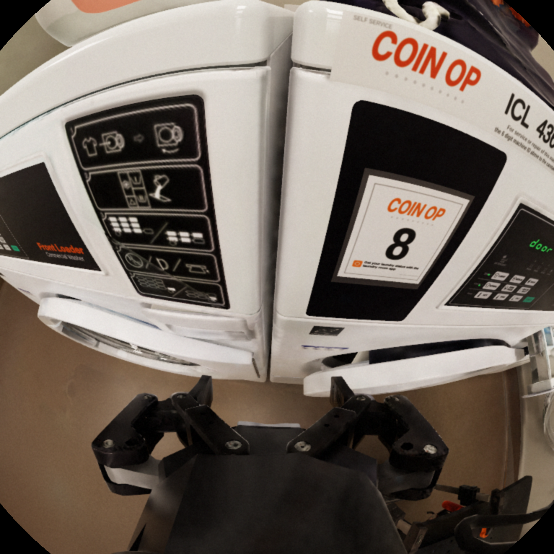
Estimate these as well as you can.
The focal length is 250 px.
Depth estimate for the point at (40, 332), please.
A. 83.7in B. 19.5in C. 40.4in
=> C
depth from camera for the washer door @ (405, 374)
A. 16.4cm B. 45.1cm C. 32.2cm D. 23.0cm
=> C
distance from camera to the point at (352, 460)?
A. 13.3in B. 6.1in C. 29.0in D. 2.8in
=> D
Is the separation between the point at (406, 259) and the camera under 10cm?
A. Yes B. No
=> B
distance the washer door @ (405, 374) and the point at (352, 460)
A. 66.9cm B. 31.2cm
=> B
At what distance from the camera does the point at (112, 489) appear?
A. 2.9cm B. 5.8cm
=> B
